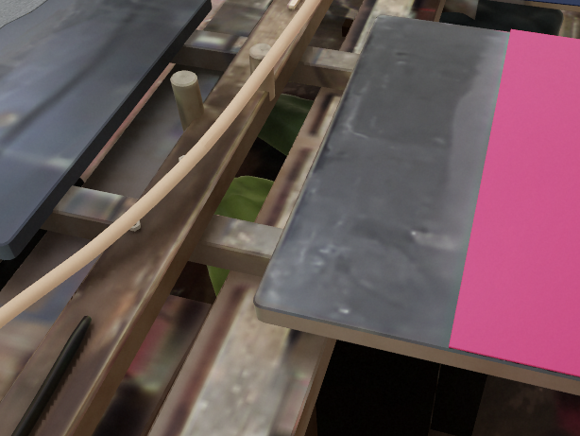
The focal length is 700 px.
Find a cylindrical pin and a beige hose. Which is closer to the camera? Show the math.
Cylindrical pin: pixel (179, 79), depth ≈ 60.7 cm
Beige hose: pixel (38, 287), depth ≈ 47.1 cm
Comparison: 47.1 < 60.7
Answer: beige hose
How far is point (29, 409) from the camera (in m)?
0.41
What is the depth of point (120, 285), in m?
0.49
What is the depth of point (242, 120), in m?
0.63
